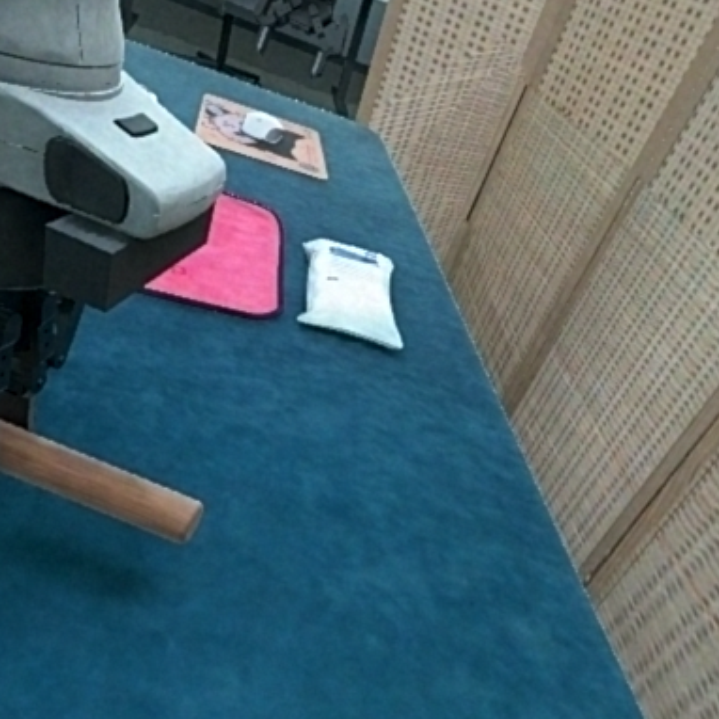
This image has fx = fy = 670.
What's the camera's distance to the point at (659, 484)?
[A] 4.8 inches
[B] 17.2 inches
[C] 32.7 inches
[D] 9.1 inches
C
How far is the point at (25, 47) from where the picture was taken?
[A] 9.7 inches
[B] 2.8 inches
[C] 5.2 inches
A
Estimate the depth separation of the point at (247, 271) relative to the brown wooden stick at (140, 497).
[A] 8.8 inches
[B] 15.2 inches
B
